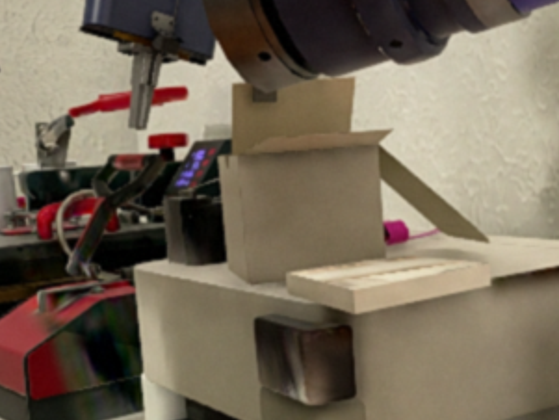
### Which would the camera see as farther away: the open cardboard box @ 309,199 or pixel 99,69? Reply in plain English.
pixel 99,69

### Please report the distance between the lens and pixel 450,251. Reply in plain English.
Close to 89.3 centimetres.

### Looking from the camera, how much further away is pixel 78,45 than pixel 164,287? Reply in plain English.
The gap is 102.1 centimetres.

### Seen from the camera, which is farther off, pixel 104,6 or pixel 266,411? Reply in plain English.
pixel 104,6

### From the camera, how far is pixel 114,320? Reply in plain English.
Roughly 108.0 centimetres from the viewpoint.

